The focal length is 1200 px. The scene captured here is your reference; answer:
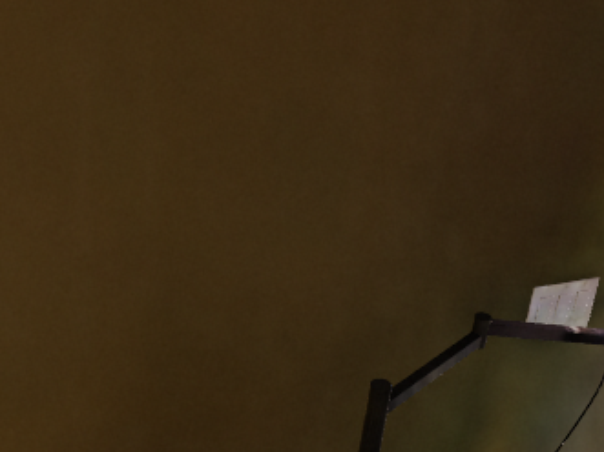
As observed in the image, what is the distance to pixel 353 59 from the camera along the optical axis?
6.007 ft

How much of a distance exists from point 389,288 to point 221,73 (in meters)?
0.527

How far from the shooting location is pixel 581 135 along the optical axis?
210.6 centimetres

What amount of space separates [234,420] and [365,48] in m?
0.672

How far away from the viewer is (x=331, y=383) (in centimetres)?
211.4

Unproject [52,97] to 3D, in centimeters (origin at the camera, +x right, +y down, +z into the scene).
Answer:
(-32.6, -16.7, 165.7)

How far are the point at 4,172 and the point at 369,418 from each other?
632mm

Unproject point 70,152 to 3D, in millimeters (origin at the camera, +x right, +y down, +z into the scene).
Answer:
(-313, -98, 1703)

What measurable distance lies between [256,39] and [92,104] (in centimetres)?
24.8

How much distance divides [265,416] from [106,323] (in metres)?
0.371

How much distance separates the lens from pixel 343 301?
204.0 cm

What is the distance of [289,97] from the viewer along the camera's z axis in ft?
5.949

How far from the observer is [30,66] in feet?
5.335

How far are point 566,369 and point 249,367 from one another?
28.67 inches

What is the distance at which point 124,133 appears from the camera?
172.6cm

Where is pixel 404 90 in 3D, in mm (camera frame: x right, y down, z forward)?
(161, -212, 1897)

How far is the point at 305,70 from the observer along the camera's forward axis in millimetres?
1804

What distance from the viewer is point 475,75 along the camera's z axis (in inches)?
76.55
